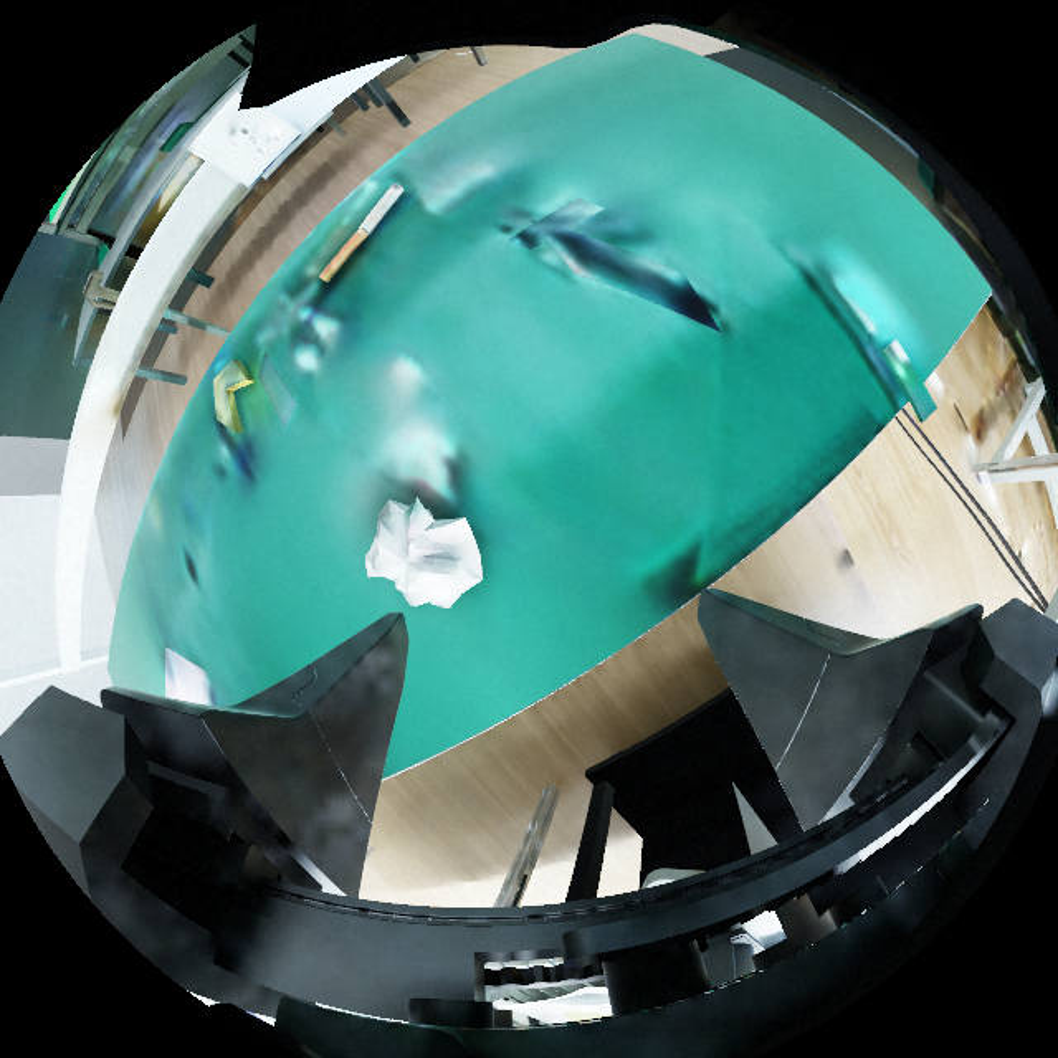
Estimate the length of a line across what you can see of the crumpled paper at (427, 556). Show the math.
Physical size ≈ 8.0 cm
Endpoints: (376, 535), (482, 579)
Size in pixels = √((482 - 376)² + (579 - 535)²) = 115 px
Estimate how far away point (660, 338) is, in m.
0.243
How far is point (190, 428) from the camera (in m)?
0.391
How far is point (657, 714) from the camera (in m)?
0.942
